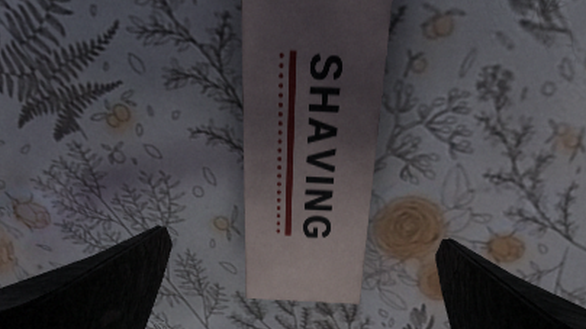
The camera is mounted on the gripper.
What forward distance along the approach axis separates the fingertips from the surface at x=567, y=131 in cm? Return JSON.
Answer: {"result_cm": 8.1}
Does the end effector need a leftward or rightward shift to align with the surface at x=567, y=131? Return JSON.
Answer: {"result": "right"}
